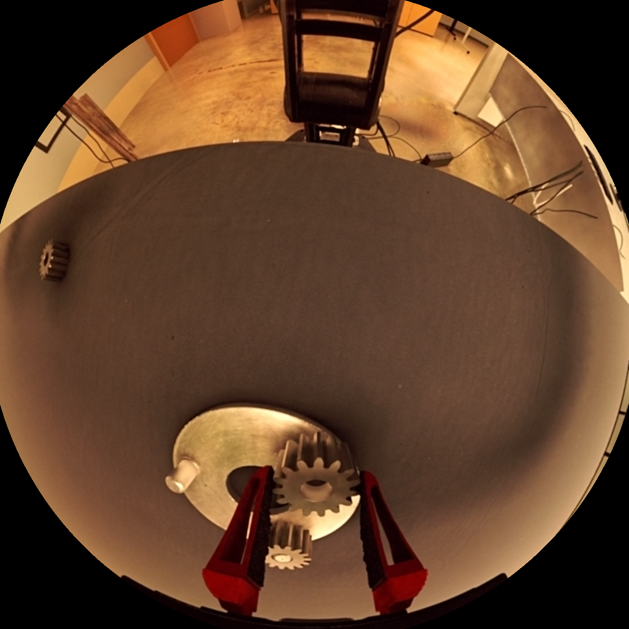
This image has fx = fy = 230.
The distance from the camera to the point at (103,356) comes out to 13 cm.
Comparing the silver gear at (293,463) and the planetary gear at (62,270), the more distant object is the planetary gear.
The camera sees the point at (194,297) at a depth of 13 cm.
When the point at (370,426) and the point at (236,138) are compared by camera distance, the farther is the point at (236,138).
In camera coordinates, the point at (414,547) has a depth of 12 cm.
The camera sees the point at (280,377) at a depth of 13 cm.
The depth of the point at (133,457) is 13 cm.
